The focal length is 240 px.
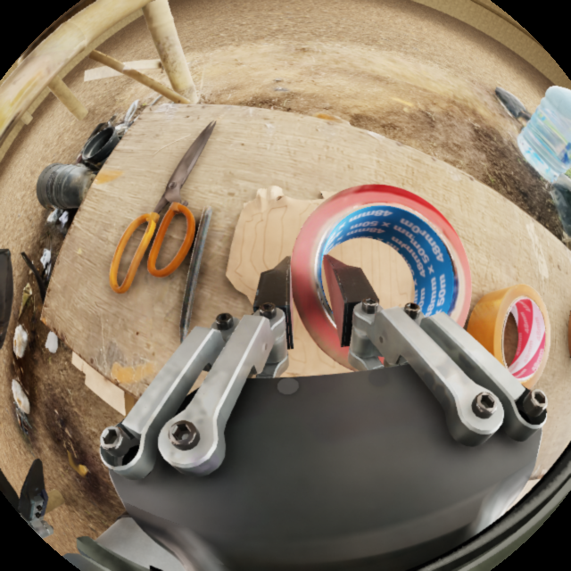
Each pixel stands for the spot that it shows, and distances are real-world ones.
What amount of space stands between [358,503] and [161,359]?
0.215 m

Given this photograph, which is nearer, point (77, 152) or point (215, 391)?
point (215, 391)

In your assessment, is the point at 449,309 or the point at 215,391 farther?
the point at 449,309

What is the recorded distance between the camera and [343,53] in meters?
0.636

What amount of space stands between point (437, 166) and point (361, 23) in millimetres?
1482

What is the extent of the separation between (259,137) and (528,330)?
368 millimetres

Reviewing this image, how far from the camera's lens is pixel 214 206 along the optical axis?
222 millimetres

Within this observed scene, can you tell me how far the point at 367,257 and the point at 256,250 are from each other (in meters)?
0.095

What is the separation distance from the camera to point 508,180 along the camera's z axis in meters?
0.504

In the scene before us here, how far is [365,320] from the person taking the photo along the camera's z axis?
0.222ft

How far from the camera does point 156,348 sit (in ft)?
0.651

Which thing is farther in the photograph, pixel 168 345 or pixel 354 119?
pixel 354 119

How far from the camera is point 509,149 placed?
544mm

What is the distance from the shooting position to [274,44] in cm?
67.8

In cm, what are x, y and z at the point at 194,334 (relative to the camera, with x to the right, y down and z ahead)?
(-2.2, 1.2, 5.6)

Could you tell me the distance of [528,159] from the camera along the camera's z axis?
20.99 inches

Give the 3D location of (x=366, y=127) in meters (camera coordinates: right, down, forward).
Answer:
(0.218, -0.427, 0.531)
